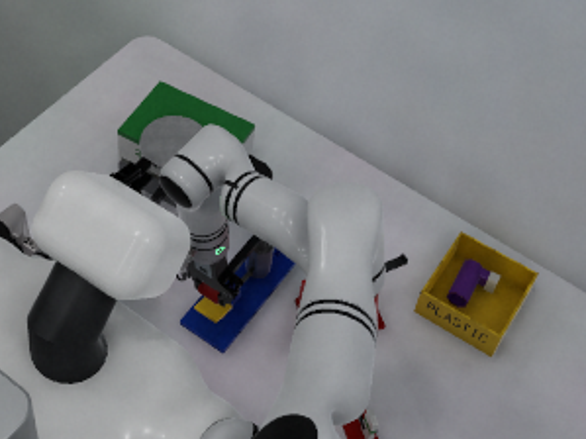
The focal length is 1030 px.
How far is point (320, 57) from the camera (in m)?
1.606
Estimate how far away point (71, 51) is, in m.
2.115
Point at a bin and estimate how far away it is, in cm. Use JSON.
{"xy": [487, 318], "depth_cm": 146.2}
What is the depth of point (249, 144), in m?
1.584
